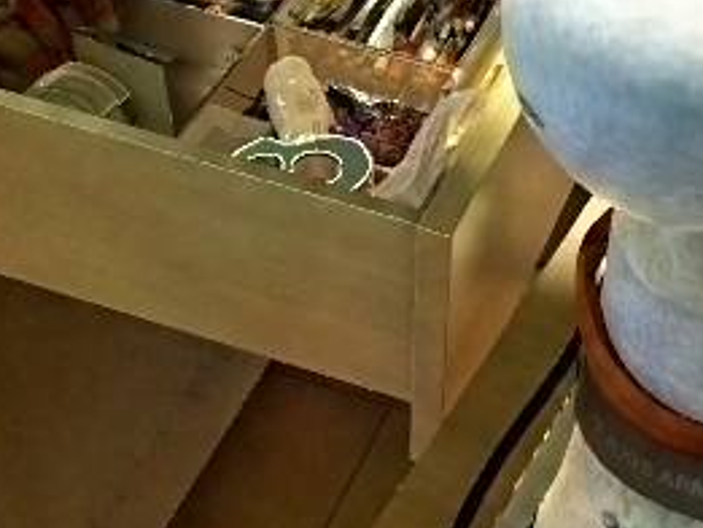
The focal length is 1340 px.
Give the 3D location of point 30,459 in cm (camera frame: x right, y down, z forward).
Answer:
(-26.3, 16.3, 116.3)

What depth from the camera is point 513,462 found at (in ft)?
2.368

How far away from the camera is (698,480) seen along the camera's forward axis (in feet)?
1.647

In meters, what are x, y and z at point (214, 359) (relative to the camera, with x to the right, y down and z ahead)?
(-0.145, 0.103, 1.480)

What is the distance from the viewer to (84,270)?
886 millimetres

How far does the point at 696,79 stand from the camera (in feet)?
1.014

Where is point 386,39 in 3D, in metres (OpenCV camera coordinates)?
(0.027, -0.170, 1.022)

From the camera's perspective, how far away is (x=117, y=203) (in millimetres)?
828

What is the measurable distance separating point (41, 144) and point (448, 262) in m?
0.265

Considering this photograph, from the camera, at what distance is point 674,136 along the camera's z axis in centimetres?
31.9

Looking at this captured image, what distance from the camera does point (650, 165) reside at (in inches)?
12.94

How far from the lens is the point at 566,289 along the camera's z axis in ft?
2.676

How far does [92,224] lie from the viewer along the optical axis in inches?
33.51
